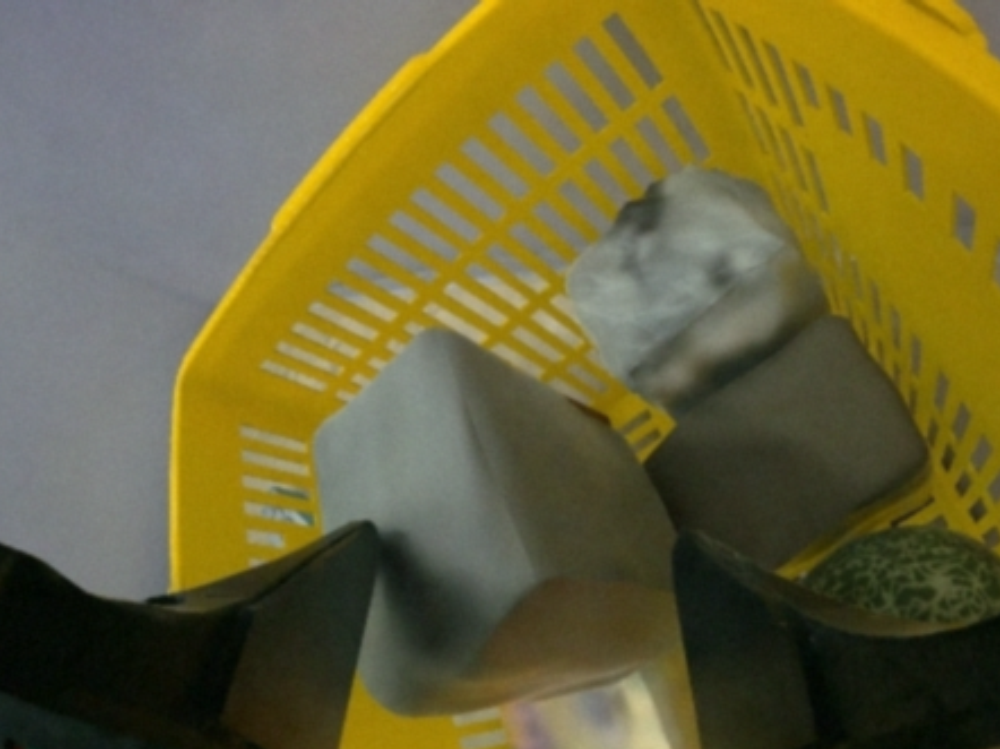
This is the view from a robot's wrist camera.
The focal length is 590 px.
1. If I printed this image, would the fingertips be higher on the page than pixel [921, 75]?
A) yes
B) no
B
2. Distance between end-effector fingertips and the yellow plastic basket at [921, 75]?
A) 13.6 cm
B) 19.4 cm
A
